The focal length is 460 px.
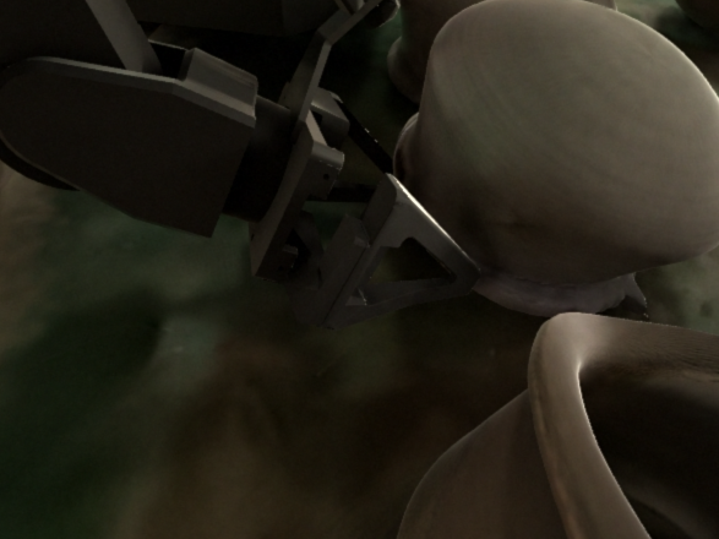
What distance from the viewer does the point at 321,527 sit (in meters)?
0.20

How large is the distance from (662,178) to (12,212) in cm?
37.3

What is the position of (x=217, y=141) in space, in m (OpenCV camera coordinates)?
(-0.053, -0.048, 0.173)

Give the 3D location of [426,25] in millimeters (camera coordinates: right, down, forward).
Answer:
(51, -186, 348)

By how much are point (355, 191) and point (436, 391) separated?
0.443 ft

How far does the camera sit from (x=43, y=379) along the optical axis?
0.23 meters

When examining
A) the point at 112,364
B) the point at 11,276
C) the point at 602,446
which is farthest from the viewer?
the point at 11,276

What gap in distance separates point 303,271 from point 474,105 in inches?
4.14

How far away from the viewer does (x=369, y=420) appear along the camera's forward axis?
22.6 cm

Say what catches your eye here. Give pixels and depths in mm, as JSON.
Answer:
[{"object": "pot", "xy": [560, 108], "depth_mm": 193}]

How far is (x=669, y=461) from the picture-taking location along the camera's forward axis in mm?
201

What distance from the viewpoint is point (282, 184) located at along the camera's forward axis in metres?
0.20

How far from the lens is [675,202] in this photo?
19.6 centimetres

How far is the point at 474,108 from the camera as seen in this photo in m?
0.20

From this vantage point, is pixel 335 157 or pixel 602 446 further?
pixel 602 446

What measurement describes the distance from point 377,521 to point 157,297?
0.17 m

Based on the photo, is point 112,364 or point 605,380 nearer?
point 605,380

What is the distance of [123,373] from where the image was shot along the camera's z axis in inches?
9.08
